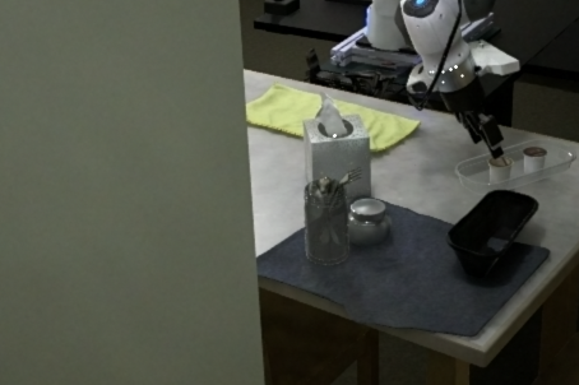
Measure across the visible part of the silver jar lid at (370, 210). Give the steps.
Actual size ≈ 6.2 cm
Edge pixels: (350, 210), (386, 210)
Apparent size = 386 − 350 = 36 px
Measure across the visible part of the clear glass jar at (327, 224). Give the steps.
Actual size ≈ 7.7 cm
Edge pixels: (304, 224), (349, 224)
Apparent size = 349 − 304 = 45 px
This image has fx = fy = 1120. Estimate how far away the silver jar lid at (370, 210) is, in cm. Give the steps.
Depth = focal length × actual size ÷ apparent size = 1120 × 6.2 ÷ 36 = 192.9 cm
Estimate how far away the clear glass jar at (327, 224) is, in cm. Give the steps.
Depth = focal length × actual size ÷ apparent size = 1120 × 7.7 ÷ 45 = 191.6 cm
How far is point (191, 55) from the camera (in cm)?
151.9
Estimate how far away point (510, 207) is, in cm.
201.1
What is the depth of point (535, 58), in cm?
280.0
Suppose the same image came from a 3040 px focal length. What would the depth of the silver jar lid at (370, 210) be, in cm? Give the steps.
Depth = focal length × actual size ÷ apparent size = 3040 × 6.2 ÷ 36 = 523.6 cm
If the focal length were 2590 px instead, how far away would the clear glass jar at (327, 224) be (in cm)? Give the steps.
Depth = focal length × actual size ÷ apparent size = 2590 × 7.7 ÷ 45 = 443.2 cm
